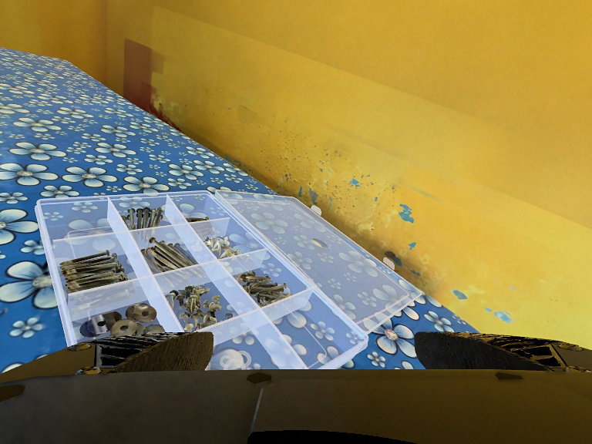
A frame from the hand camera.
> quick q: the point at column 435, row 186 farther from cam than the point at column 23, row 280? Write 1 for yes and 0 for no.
1
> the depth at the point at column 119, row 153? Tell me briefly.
Around 18.9 inches.
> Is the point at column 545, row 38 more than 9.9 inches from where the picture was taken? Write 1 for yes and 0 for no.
1
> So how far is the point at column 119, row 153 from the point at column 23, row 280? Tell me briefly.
12.2 inches or so.
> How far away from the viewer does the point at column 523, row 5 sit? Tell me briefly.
I'd say 18.1 inches.
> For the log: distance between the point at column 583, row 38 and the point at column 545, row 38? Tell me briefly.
Approximately 1.9 inches.
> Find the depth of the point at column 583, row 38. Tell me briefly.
That's 17.3 inches.
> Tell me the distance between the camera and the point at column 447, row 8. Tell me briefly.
Roughly 19.8 inches.
